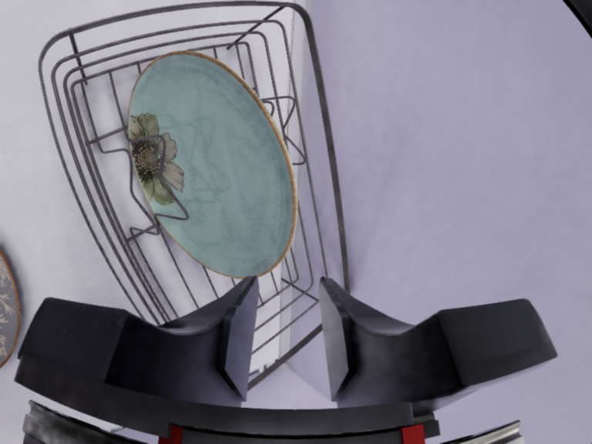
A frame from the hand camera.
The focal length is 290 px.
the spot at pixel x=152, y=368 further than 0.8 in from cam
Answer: Yes.
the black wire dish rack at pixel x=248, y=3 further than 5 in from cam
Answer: Yes.
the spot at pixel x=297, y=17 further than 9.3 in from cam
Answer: Yes.
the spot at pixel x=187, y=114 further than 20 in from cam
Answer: No.
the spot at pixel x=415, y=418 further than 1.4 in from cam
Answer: Yes.
